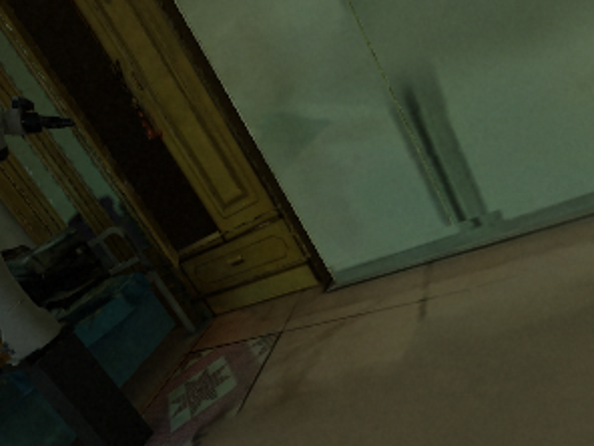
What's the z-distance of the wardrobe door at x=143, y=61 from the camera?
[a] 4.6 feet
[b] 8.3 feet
[a] 4.6 feet
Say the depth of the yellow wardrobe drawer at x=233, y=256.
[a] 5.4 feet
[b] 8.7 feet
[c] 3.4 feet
[a] 5.4 feet
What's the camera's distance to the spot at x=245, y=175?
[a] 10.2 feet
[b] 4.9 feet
[b] 4.9 feet
